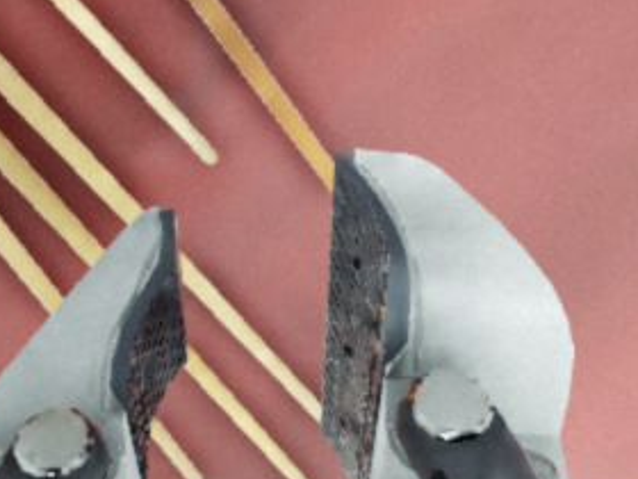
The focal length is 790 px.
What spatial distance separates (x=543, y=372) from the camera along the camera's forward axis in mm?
87

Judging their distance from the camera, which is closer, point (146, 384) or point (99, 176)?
point (146, 384)

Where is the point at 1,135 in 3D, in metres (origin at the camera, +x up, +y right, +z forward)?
(0.028, -0.087, 0.212)

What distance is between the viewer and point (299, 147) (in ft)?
0.776

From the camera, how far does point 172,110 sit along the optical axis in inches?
8.73

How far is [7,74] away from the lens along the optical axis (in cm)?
20.4

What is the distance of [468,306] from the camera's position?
0.084m

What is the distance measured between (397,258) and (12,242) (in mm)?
168

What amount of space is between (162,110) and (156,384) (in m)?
0.124

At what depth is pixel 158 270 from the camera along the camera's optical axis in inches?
4.21

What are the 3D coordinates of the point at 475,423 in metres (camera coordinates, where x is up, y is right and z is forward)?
(-0.017, 0.014, 0.076)

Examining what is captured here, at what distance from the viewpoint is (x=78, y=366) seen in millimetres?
95

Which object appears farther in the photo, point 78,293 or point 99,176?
point 99,176

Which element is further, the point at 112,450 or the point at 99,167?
the point at 99,167

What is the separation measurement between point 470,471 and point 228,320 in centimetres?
18.4

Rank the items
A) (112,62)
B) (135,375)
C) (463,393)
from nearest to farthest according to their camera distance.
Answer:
1. (463,393)
2. (135,375)
3. (112,62)

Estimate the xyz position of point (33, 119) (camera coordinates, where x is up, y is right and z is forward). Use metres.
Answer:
(0.032, -0.078, 0.211)

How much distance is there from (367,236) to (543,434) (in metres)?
0.030

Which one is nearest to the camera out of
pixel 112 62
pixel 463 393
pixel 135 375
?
pixel 463 393

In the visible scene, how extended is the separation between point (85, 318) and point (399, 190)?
0.043m

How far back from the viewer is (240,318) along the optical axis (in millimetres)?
253

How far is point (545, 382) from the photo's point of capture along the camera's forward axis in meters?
0.087

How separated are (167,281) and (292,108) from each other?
133mm
